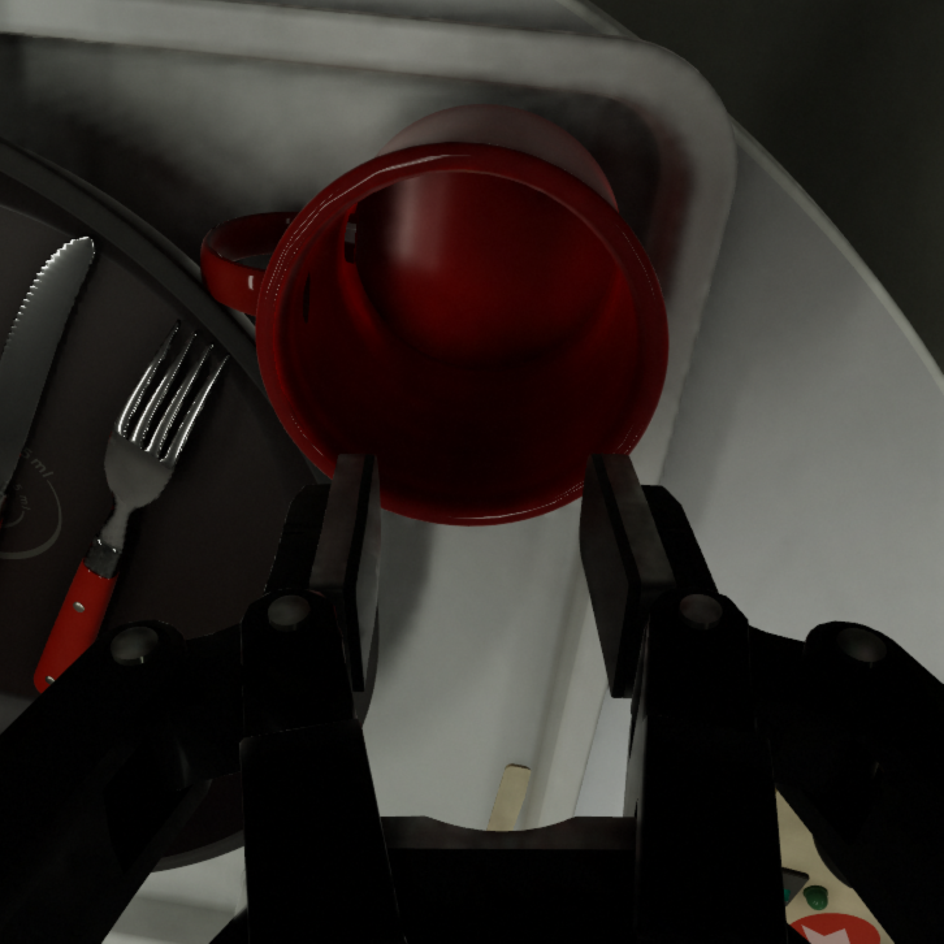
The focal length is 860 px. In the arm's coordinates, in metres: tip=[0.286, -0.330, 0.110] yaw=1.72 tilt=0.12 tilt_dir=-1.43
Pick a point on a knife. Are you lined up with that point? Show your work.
Knife: pixel (20, 398)
Where the gripper would land: (513, 268)
Gap right in the image ≈ -0.165 m
Gap up in the image ≈ -0.050 m
Image right, in the arm's axes = (cos(yaw), sin(yaw)) = (cos(1.72), sin(1.72)) = (-0.149, 0.989)
Image up, in the arm's axes = (-sin(yaw), cos(yaw)) = (-0.989, -0.149)
Move = gap right × image right + gap up × image up = -0.165 × (-0.149, 0.989) + (-0.050) × (-0.989, -0.149) = (0.074, -0.156) m
Goal = tip + move = (0.286, -0.330) + (0.074, -0.156) = (0.360, -0.486) m
Distance to move = √(0.074² + (-0.156)²) = 0.173 m
Lined up (within 0.02 m)? 0.173 ≥ 0.02, so no
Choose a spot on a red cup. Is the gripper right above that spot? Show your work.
Red cup: pixel (455, 285)
Where the gripper would land: (513, 268)
Gap right in the image ≈ -0.018 m
Gap up in the image ≈ -0.006 m
Image right, in the arm's axes = (cos(yaw), sin(yaw)) = (cos(1.72), sin(1.72)) = (-0.149, 0.989)
Image up, in the arm's axes = (-sin(yaw), cos(yaw)) = (-0.989, -0.149)
Move = gap right × image right + gap up × image up = -0.018 × (-0.149, 0.989) + (-0.006) × (-0.989, -0.149) = (0.009, -0.017) m
Goal = tip + move = (0.286, -0.330) + (0.009, -0.017) = (0.295, -0.347) m
Distance to move = √(0.009² + (-0.017)²) = 0.019 m
Lined up (within 0.02 m)? 0.019 < 0.02, so yes
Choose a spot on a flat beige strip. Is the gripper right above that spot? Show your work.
Flat beige strip: pixel (503, 810)
Where the gripper would land: (513, 268)
Gap right in the image ≈ 0.006 m
Gap up in the image ≈ -0.254 m
Image right, in the arm's axes = (cos(yaw), sin(yaw)) = (cos(1.72), sin(1.72)) = (-0.149, 0.989)
Image up, in the arm's axes = (-sin(yaw), cos(yaw)) = (-0.989, -0.149)
Move = gap right × image right + gap up × image up = 0.006 × (-0.149, 0.989) + (-0.254) × (-0.989, -0.149) = (0.250, 0.044) m
Goal = tip + move = (0.286, -0.330) + (0.250, 0.044) = (0.536, -0.286) m
Distance to move = √(0.250² + 0.044²) = 0.254 m
Lined up (within 0.02 m)? 0.254 ≥ 0.02, so no
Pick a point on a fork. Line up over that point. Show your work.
Fork: pixel (90, 585)
Where the gripper would land: (513, 268)
Gap right in the image ≈ -0.151 m
Gap up in the image ≈ -0.123 m
Image right, in the arm's axes = (cos(yaw), sin(yaw)) = (cos(1.72), sin(1.72)) = (-0.149, 0.989)
Image up, in the arm's axes = (-sin(yaw), cos(yaw)) = (-0.989, -0.149)
Move = gap right × image right + gap up × image up = -0.151 × (-0.149, 0.989) + (-0.123) × (-0.989, -0.149) = (0.144, -0.131) m
Goal = tip + move = (0.286, -0.330) + (0.144, -0.131) = (0.430, -0.461) m
Distance to move = √(0.144² + (-0.131)²) = 0.195 m
Already lined up (within 0.02 m)? 0.195 ≥ 0.02, so no
